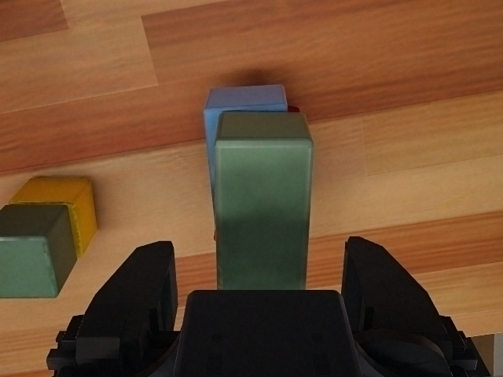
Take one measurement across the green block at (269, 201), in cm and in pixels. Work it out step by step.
True span ≈ 3.0 cm
Edge pixels: (214, 201), (311, 201)
Span in pixels = 311 − 214 = 97 px
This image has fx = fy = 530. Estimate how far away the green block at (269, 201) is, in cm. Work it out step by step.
Distance from the camera = focal length × true span / span in pixels = 530 × 3.0 / 97 = 16.4 cm
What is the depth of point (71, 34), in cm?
22.8
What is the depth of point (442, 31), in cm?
22.6
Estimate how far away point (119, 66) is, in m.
0.234
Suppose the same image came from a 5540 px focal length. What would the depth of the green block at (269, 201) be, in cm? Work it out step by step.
Distance from the camera = focal length × true span / span in pixels = 5540 × 3.0 / 97 = 171.3 cm
